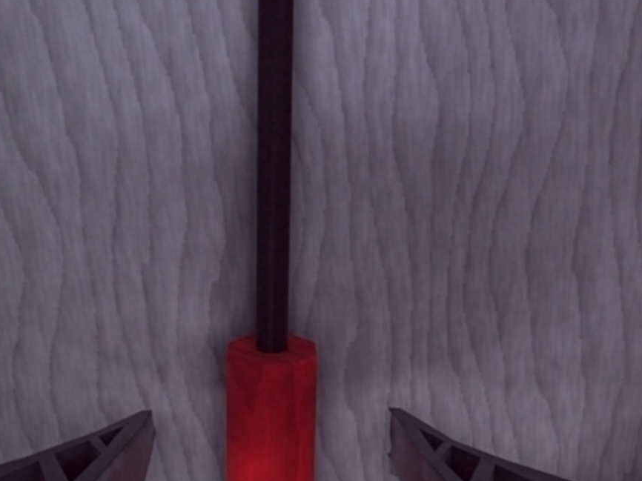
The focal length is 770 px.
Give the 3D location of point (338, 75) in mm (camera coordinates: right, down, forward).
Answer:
(3, -25, 117)

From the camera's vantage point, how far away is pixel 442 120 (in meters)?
0.12

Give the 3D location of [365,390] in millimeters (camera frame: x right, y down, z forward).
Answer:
(8, 26, 131)

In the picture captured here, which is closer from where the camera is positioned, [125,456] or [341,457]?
[125,456]

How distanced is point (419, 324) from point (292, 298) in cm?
2.2

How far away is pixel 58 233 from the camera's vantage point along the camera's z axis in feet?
0.40

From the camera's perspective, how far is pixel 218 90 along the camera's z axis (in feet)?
0.38

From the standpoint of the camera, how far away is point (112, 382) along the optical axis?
12.8 centimetres

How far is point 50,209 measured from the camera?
0.12 meters

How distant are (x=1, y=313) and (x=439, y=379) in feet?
0.24

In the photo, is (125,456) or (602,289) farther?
(602,289)

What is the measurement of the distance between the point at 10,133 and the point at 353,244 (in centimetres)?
5.5

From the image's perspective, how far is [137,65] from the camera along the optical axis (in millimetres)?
115

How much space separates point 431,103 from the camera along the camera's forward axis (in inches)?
4.67

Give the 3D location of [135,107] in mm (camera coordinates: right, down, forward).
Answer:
(-28, -20, 116)

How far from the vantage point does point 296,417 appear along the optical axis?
0.12m

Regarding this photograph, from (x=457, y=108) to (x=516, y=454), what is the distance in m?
0.06

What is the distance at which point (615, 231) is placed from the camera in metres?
0.13

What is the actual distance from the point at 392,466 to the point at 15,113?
77 mm

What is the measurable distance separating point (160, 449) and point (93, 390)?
1.6 cm
